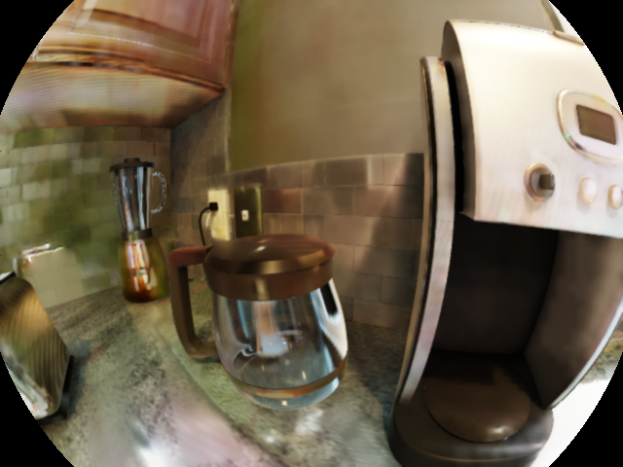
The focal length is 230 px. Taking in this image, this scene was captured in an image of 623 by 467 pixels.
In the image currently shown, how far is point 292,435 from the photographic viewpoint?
17.1 cm

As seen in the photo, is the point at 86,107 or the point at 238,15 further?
the point at 238,15

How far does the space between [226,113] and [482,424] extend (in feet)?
2.278

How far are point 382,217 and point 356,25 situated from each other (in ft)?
1.192

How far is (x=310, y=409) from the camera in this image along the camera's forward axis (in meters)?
0.209

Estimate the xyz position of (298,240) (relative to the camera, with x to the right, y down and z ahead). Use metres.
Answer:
(-0.013, 0.007, 0.229)

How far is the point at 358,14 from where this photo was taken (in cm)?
28.6

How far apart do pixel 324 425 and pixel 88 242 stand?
0.712 meters

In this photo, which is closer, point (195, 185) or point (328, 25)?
point (328, 25)

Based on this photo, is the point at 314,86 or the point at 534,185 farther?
the point at 314,86

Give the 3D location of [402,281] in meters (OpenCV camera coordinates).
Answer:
(0.145, 0.077, 0.340)

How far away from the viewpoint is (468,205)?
0.329 feet

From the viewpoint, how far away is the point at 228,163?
0.496m

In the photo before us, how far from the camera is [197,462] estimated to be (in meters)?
0.121

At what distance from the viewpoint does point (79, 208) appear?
0.398 metres

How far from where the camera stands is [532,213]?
2.71 inches

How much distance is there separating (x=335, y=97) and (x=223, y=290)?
35.4 cm

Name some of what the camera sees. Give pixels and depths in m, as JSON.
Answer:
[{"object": "blender lid", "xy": [136, 163], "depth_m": 0.401}, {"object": "coffee carafe lid", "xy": [308, 248], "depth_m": 0.201}, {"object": "glass coffee carafe", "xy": [304, 320], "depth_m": 0.183}, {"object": "blender jug", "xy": [135, 200], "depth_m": 0.420}]
